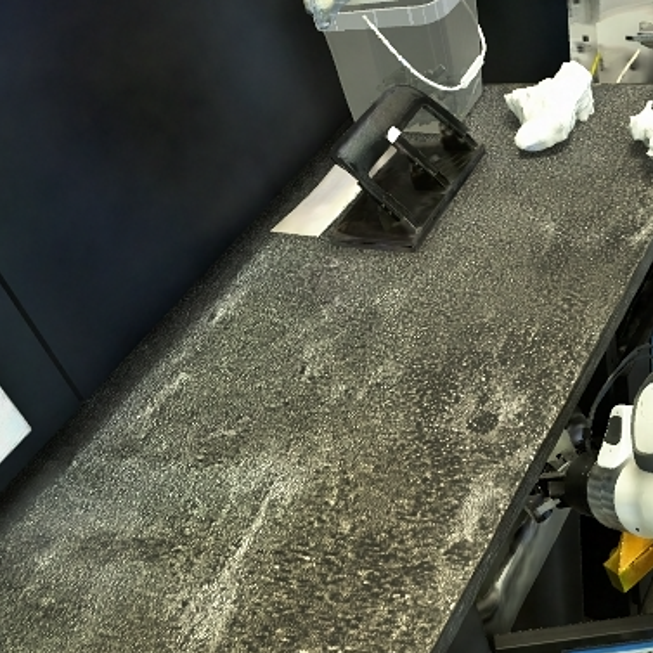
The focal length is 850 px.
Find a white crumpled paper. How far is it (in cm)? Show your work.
Pixel: (546, 104)
Edge pixels: (521, 125), (590, 87)
Size in pixels = √((590 - 521)² + (125 - 87)²) = 79 px
Physical size ≈ 11.6 cm
Distance = focal length × physical size / size in pixels = 850 × 11.6 / 79 = 124.8 cm
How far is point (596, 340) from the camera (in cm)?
100.4
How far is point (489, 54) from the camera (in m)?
1.98
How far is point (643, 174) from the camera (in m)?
1.20
